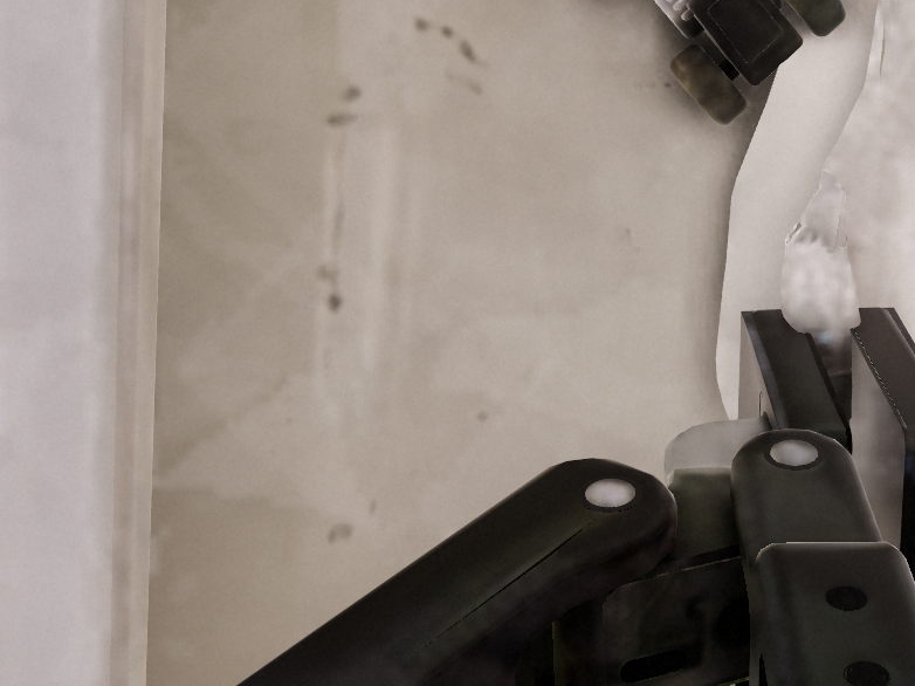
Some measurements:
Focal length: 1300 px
The up/down move of the end effector in its own frame that lines it up with the tiny toy buggy at (714, 2) is 4.3 cm up.
To center on the tiny toy buggy at (714, 2), the arm must translate left.
Ignoring sideways offset, the tiny toy buggy at (714, 2) is ahead of the fingertips along the tool axis by 3.5 cm.
